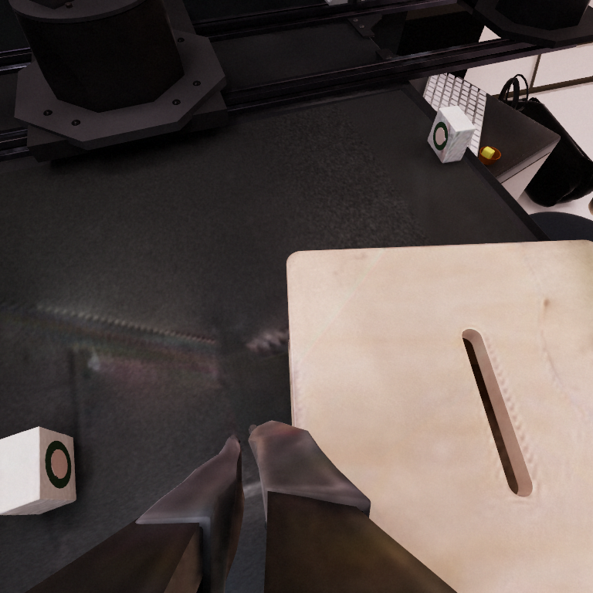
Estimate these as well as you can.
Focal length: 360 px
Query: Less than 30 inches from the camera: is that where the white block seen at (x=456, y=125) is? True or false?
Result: true
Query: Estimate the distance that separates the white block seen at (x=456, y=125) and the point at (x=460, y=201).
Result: about 2.7 inches
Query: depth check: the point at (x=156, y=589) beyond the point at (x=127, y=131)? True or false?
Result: false
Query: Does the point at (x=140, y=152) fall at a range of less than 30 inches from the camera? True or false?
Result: true
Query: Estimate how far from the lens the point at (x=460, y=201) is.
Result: about 13.3 inches
